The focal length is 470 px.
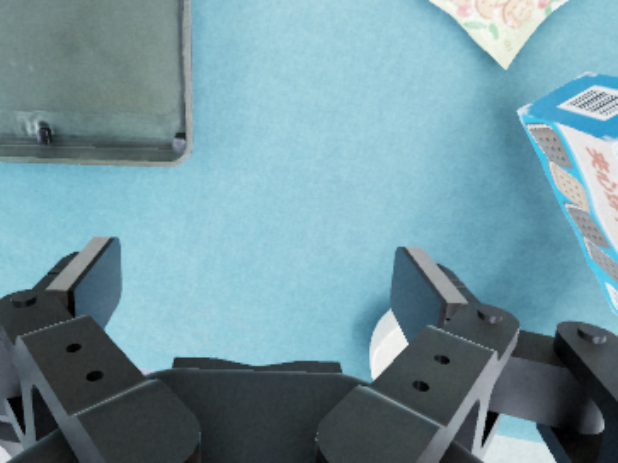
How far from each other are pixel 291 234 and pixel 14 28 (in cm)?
30.4

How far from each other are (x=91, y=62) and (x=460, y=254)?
0.399 metres

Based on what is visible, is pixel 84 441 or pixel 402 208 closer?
pixel 84 441

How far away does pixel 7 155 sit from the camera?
0.366 metres

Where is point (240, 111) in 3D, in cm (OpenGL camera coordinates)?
(-6.1, 10.8, -40.7)

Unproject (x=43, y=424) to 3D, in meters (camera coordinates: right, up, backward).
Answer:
(-0.047, -0.034, -0.083)

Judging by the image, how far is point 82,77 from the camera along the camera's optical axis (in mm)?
371

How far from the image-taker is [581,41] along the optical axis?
1.363 feet

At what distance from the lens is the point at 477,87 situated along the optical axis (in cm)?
42.4

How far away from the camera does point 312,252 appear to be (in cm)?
49.0

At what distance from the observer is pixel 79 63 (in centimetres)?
36.5

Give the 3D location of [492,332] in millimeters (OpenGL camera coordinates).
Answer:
(37, -20, -104)

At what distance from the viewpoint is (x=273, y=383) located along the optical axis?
0.276 ft

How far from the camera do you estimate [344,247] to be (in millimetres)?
491

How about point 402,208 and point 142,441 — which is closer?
point 142,441

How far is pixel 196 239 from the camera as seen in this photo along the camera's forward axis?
46.6 centimetres

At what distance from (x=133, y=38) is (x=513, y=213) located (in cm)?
39.3

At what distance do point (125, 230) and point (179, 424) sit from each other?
42.4cm

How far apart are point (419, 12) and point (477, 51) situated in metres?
0.063

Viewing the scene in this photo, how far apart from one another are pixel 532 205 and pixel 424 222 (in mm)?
106
